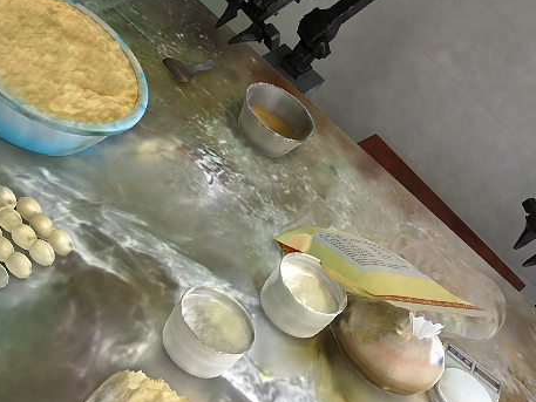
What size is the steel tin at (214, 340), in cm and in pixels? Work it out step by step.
Physical size ≈ 15.0 cm
Opposite edges: (177, 303), (236, 361)
Apparent size = sqrt((236 - 177)^2 + (361 - 303)^2) = 83 px
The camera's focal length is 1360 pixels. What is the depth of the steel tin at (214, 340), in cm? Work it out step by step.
Depth = focal length * physical size / apparent size = 1360 * 15.0 / 83 = 245.8 cm
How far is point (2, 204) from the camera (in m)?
2.487
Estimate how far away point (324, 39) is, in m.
3.244
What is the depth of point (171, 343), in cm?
245.1
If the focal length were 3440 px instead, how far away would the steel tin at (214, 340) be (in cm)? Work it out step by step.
Depth = focal length * physical size / apparent size = 3440 * 15.0 / 83 = 621.7 cm
